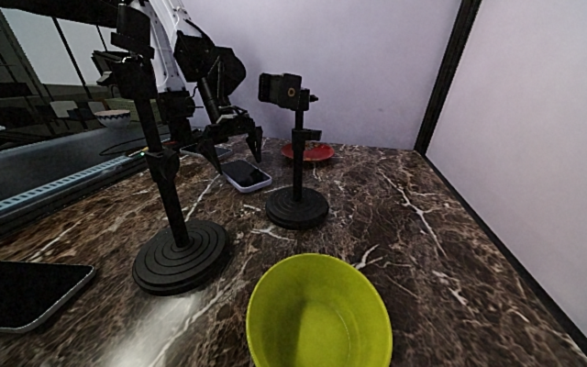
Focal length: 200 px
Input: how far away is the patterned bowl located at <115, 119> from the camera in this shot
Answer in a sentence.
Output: It's 75.2 cm away.
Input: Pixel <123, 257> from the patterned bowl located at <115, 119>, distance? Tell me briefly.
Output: About 74.7 cm apart.
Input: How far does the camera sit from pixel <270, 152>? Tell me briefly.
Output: Roughly 60.8 cm.
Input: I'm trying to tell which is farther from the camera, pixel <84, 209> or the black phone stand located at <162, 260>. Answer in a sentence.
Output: Pixel <84, 209>, it's more distant.
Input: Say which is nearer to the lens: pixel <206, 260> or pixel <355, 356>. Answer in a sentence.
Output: Pixel <355, 356> is nearer the lens.
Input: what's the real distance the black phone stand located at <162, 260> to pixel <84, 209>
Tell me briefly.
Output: Looks like 24.6 cm.
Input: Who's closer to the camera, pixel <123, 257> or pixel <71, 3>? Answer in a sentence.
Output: The closer one is pixel <71, 3>.
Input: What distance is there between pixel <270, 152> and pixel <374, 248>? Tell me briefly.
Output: Close to 41.9 cm.
